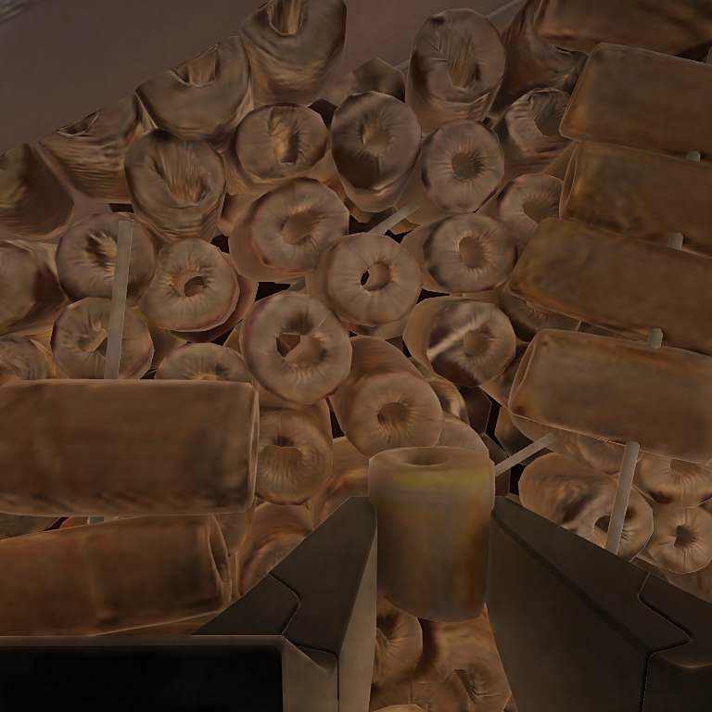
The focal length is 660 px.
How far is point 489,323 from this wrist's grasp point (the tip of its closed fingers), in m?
0.055

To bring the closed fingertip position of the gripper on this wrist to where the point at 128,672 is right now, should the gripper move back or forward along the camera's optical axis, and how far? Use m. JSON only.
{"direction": "back", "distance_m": 0.075}

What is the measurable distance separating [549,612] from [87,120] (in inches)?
4.05

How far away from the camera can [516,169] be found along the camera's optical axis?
0.160 meters

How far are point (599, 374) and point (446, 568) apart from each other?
50mm

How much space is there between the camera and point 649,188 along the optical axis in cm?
12.6

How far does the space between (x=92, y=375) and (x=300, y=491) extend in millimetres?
44

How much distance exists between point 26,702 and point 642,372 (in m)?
0.112

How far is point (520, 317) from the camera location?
0.152 m

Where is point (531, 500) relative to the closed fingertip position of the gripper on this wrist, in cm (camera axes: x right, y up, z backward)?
(3.6, -1.0, -6.7)

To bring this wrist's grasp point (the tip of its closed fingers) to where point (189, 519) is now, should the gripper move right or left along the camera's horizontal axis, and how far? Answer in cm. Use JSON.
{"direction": "left", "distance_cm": 3.7}

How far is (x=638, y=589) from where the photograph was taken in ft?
0.231

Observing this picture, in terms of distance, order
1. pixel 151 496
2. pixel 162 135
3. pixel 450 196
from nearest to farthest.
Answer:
pixel 151 496, pixel 162 135, pixel 450 196

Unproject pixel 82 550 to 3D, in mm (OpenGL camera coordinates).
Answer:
(-42, -30, -103)

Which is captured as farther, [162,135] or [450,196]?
[450,196]

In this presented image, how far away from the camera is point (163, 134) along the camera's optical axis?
0.118m

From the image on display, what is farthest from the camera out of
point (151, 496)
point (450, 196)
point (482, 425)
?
point (482, 425)

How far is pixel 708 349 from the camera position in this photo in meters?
0.126

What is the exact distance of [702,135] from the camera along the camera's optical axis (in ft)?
0.418

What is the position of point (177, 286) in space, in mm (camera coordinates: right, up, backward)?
(-38, 15, -143)

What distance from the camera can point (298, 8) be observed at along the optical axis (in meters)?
0.118

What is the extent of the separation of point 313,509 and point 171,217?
66mm

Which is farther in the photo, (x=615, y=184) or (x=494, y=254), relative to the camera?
(x=494, y=254)

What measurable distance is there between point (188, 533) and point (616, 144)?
0.111 m

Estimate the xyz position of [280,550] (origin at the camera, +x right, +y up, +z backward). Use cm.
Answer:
(-1.5, -3.8, -12.9)

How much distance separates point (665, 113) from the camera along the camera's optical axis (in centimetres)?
12.7

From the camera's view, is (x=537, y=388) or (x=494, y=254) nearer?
(x=537, y=388)
